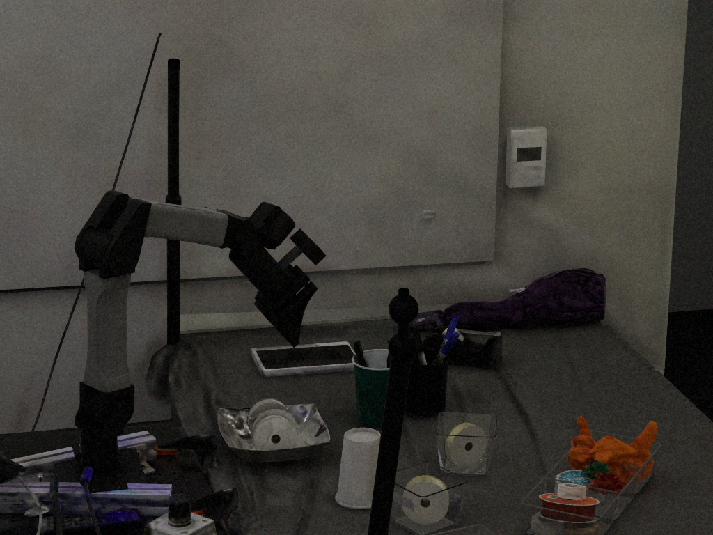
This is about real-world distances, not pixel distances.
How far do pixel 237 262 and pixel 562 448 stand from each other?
665 millimetres

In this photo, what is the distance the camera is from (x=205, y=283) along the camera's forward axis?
402.1 cm

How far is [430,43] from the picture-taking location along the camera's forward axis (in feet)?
12.978

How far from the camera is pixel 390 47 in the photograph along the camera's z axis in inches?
155.15

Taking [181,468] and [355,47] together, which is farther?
[355,47]

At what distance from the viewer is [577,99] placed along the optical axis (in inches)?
160.27

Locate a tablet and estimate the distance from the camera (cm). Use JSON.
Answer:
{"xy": [312, 355], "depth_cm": 387.6}

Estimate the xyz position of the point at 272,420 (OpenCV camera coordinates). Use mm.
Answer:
(-144, 262, 3414)

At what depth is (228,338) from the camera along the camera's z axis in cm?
400.1

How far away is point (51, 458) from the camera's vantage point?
3305 millimetres

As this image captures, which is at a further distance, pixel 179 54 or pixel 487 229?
pixel 487 229

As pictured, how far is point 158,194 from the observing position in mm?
3934

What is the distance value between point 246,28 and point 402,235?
0.544 m

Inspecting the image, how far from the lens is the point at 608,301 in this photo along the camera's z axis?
4232 mm

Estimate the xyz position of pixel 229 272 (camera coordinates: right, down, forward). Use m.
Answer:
(-0.256, 0.009, 4.018)

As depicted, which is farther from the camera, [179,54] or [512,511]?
[179,54]

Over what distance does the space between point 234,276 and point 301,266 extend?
0.138 meters

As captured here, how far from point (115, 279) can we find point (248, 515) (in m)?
0.440
